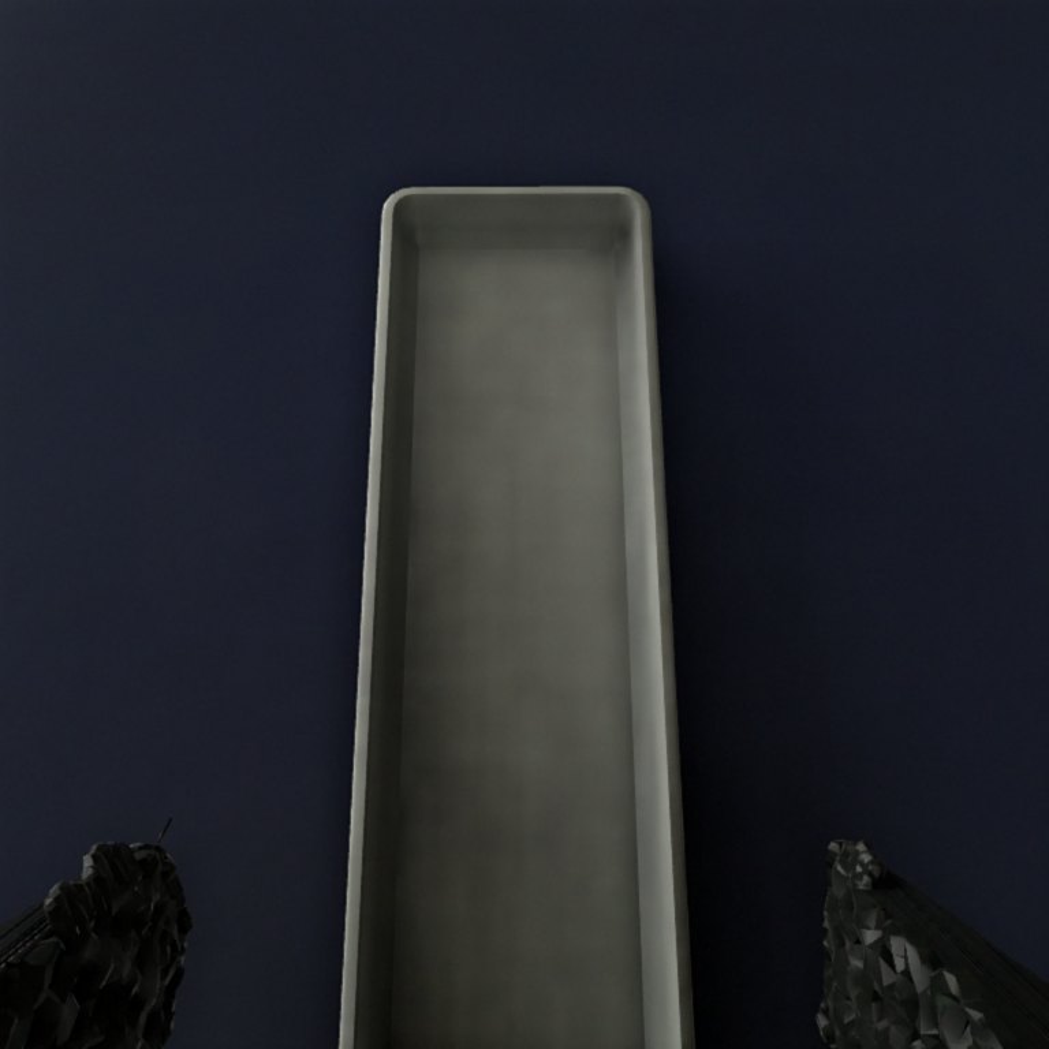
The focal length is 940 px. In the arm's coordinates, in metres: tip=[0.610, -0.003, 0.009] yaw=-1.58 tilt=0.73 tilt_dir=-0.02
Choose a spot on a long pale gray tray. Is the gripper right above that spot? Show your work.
Long pale gray tray: pixel (530, 480)
Where the gripper would land: (505, 878)
Offset right in the picture ≈ 0.003 m
Offset up in the picture ≈ 0.060 m
Picture right, in the arm's axes = (cos(yaw), sin(yaw)) = (cos(-1.58), sin(-1.58)) = (-0.009, -1.000)
Picture up, in the arm's axes = (-sin(yaw), cos(yaw)) = (1.000, -0.009)
Move = offset right × picture right + offset up × picture up = 0.003 × (-0.009, -1.000) + 0.060 × (1.000, -0.009) = (0.060, -0.004) m
Target = tip + move = (0.610, -0.003) + (0.060, -0.004) = (0.670, -0.007) m
Length of the move = √(0.060² + (-0.004)²) = 0.060 m
Lined up (within 0.02 m)? 0.060 ≥ 0.02, so no
